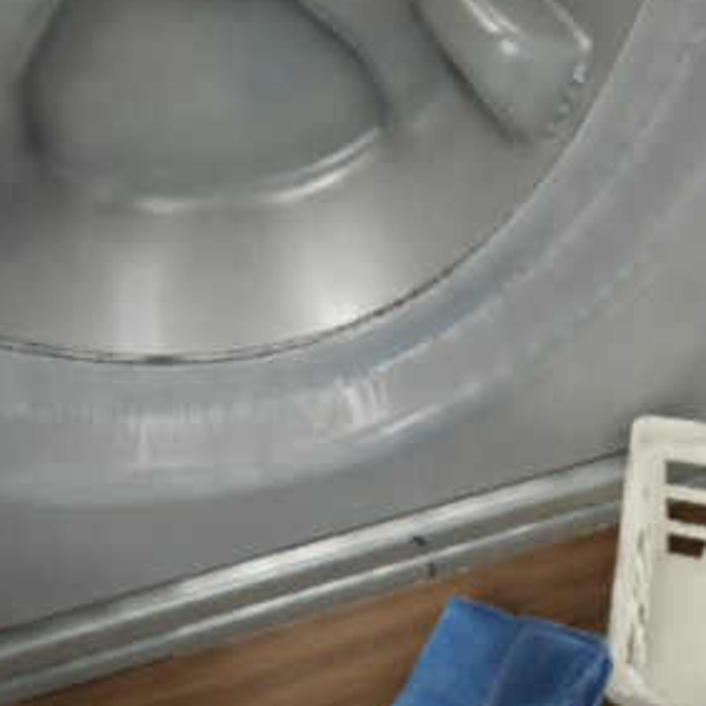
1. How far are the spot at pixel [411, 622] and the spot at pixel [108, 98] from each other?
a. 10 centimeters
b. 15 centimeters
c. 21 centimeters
c.
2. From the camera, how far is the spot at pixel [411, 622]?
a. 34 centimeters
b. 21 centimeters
b.
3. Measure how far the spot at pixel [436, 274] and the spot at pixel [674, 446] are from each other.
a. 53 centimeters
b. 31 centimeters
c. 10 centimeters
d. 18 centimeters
c.
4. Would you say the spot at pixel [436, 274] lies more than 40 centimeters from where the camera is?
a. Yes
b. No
b.
